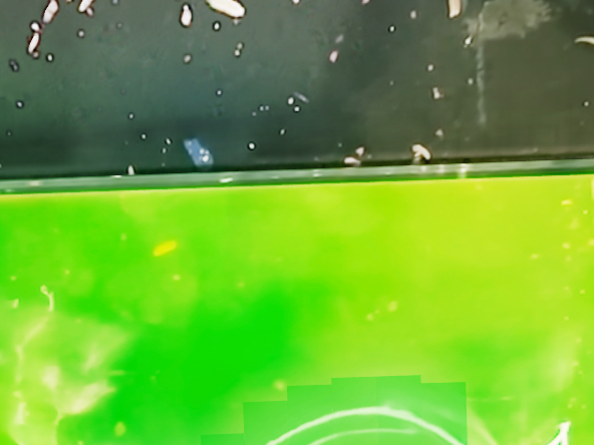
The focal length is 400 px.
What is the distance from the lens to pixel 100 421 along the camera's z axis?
0.466ft

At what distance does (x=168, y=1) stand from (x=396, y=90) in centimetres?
8.8

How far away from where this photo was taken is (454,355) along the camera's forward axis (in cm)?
12.9

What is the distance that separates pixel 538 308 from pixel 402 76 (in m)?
0.094

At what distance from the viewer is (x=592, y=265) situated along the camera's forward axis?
0.126 metres

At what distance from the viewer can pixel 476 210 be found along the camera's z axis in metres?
0.132

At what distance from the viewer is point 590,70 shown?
0.139 metres

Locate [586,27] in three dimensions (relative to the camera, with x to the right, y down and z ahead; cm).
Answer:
(10.4, -6.9, 14.1)

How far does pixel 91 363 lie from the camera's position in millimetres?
144

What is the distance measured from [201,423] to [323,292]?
6.2cm

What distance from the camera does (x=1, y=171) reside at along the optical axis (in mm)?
162

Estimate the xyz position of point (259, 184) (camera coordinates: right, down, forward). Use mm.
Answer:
(-11, -12, 142)

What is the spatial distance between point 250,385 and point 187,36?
12.6cm

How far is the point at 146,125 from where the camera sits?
15.7 cm

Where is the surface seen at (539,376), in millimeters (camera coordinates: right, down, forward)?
(83, 53, 125)

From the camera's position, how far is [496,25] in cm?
14.5

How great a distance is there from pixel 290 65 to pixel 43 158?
95 millimetres

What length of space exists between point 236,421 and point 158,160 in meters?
0.096
